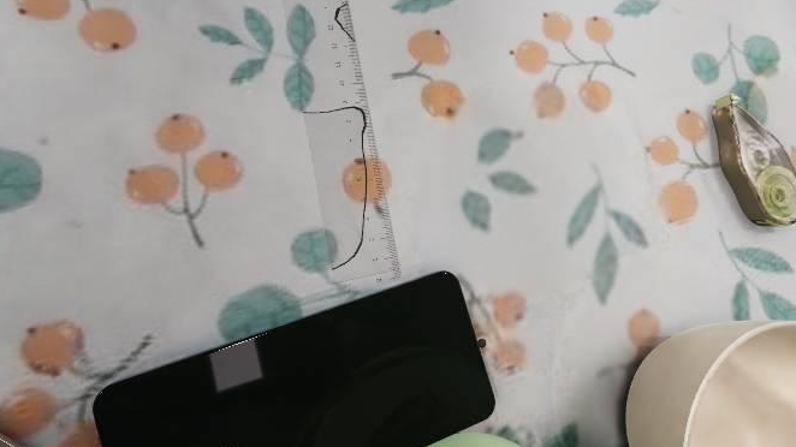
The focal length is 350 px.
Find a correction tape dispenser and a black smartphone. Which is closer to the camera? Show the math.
Correction tape dispenser: at (743, 160), depth ≈ 20.8 cm
Black smartphone: at (423, 382), depth ≈ 16.4 cm
Compare the depths: 16.4 < 20.8
Closer to the camera: black smartphone
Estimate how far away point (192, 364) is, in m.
0.147
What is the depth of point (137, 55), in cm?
16.3
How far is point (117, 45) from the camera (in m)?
0.162
